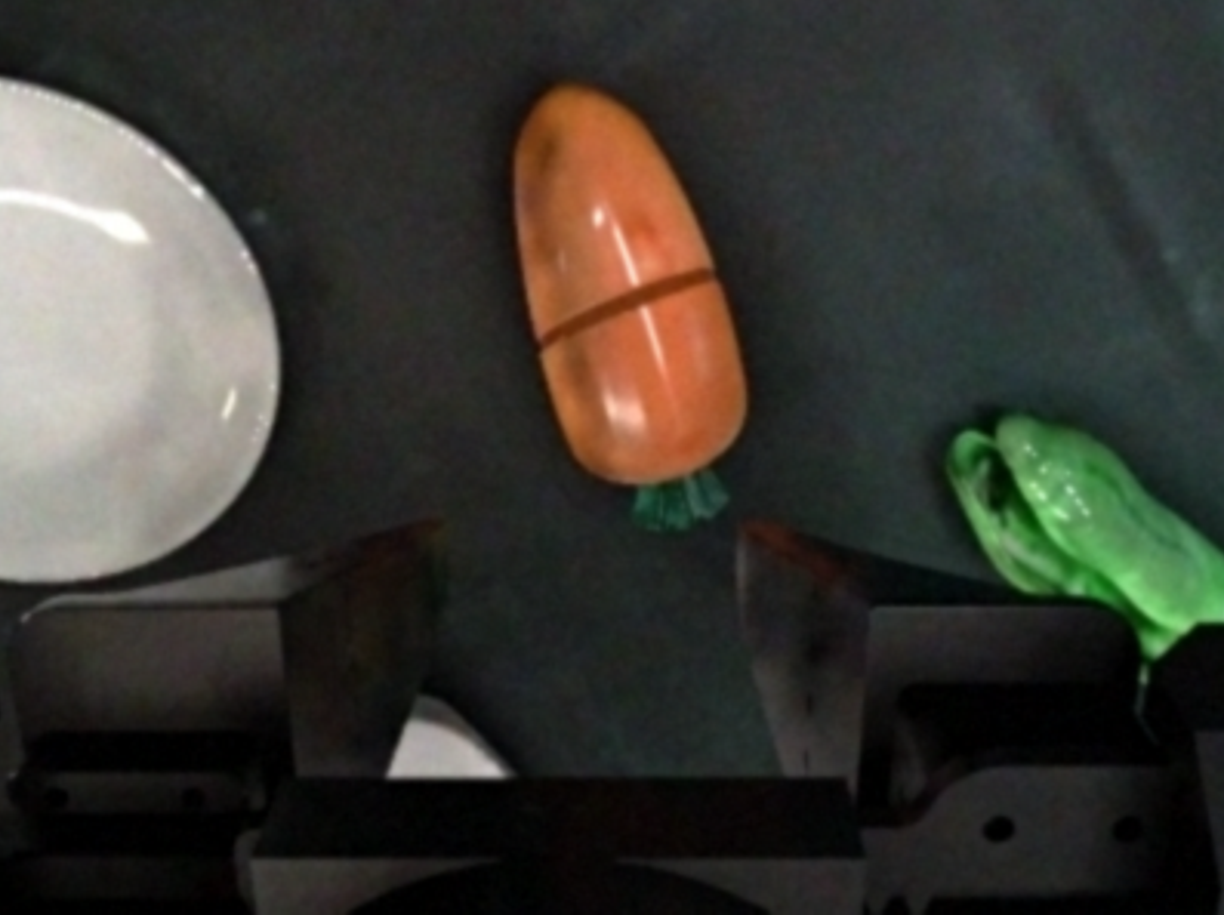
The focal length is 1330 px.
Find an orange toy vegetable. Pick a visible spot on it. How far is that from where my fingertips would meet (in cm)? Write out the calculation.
Where the fingertips would meet: pixel (592, 542), depth ~ 21.2 cm
Orange toy vegetable: pixel (642, 352), depth ~ 22.2 cm
Ahead = object depth - fingertip depth = 22.2 - 21.2 = 1.0 cm
Right of the fingertips ~ 0.8 cm
Down from the fingertips ~ -3.0 cm
Straight-line distance = sqrt(ahead**2 + right**2 + down**2) = sqrt(1.0**2 + 0.8**2 + (-3.0)**2) = 3.3 cm
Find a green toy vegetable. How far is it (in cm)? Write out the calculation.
Pixel: (1133, 537)
Edge pixels: (1097, 569), (1157, 502)
Size in pixels = sqrt((1157 - 1097)**2 + (569 - 502)**2) = 90 px
Actual size ~ 1.9 cm
Depth = focal length * actual size / size in pixels = 1330 * 1.9 / 90 = 28.1 cm
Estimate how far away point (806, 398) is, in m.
0.264
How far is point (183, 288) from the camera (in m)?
0.247
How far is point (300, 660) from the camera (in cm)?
14.4
